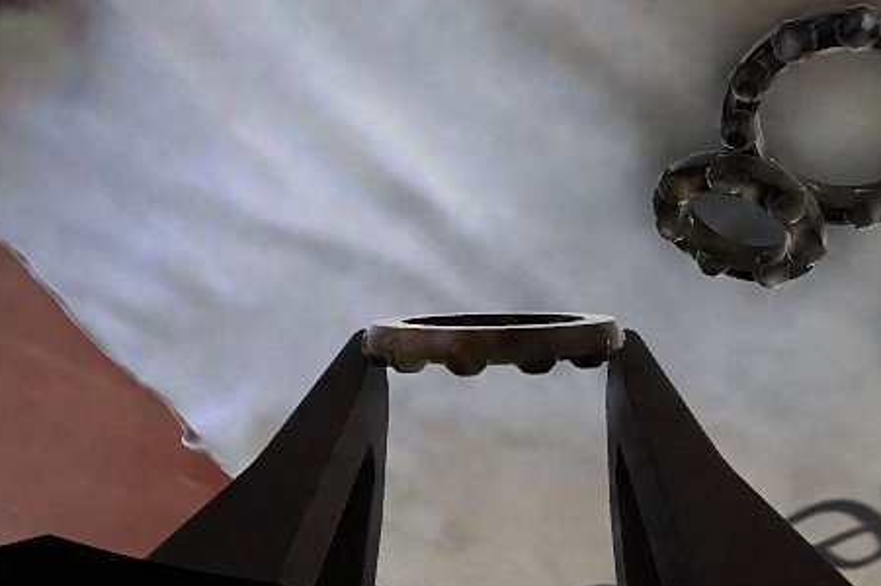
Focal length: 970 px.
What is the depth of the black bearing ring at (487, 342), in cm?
11.5
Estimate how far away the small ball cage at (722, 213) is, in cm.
13.6
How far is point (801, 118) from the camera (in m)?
0.13
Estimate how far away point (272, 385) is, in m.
0.21
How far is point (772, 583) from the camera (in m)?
0.08
